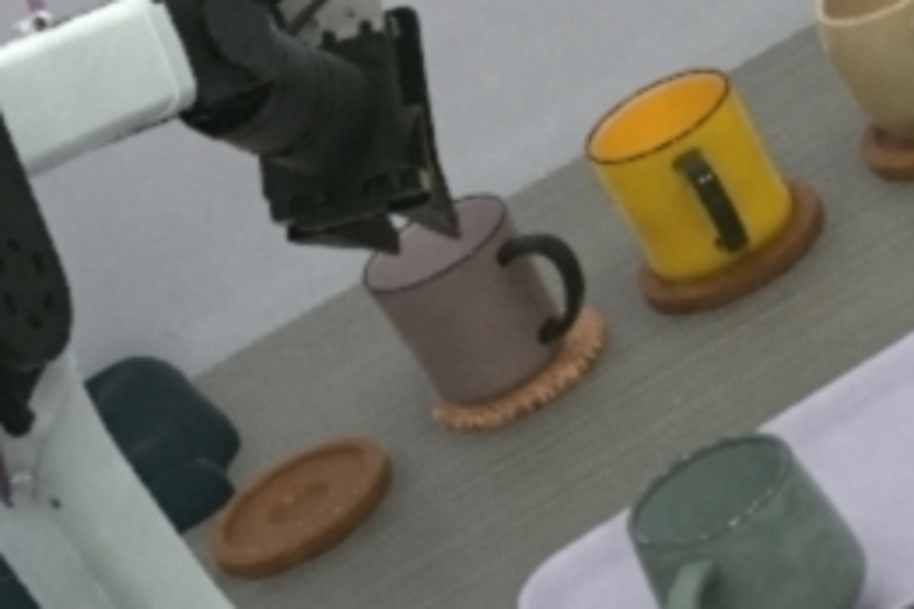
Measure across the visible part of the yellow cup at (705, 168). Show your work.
Physical size ~ 8.3 cm
Edges: (621, 213), (759, 141)
Size in pixels = sqrt((759 - 621)**2 + (213 - 141)**2) = 156 px
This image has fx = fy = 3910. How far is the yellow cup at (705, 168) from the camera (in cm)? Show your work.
Distance = focal length * physical size / size in pixels = 3910 * 8.3 / 156 = 208.0 cm
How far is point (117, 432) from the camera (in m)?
2.26
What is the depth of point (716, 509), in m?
1.76
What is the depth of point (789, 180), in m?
2.14
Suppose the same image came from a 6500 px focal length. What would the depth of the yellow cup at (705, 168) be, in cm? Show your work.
Distance = focal length * physical size / size in pixels = 6500 * 8.3 / 156 = 345.8 cm
